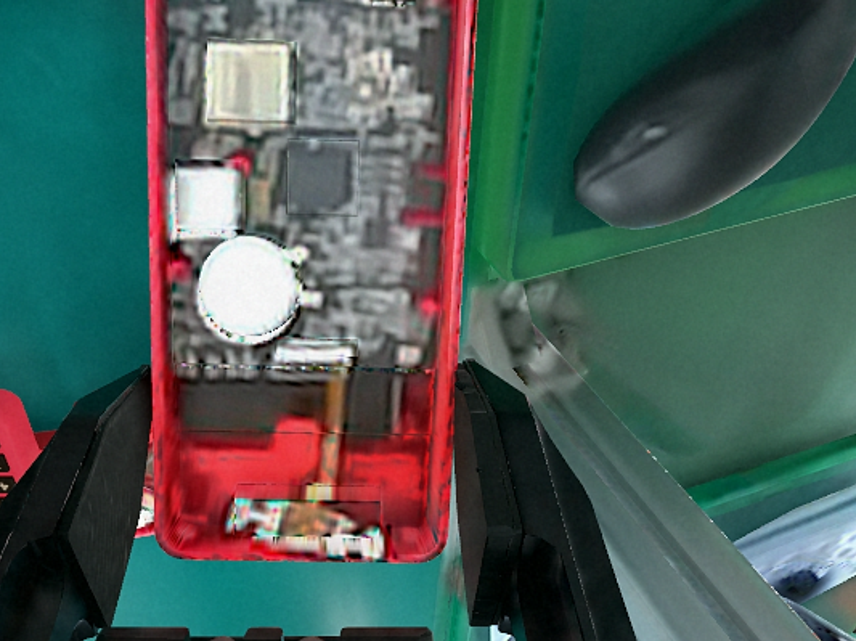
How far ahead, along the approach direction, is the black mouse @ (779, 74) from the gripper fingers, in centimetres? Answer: About 10 cm along the axis.
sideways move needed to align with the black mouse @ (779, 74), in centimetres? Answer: Just about 14 cm to the right.
